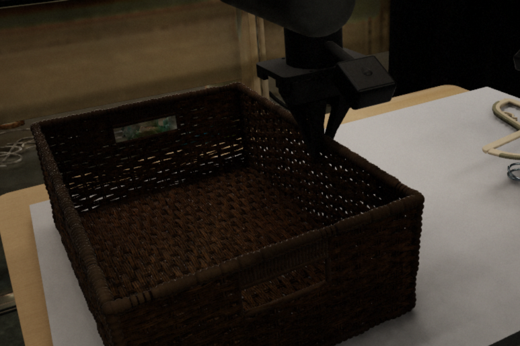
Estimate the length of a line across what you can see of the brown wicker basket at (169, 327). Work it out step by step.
Physical size ≈ 31.6 cm
Opposite edges: (72, 267), (424, 197)
Apparent size = √((424 - 72)² + (267 - 197)²) = 359 px
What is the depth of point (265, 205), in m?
0.76
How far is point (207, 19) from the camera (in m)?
2.23
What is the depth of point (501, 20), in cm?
212.3
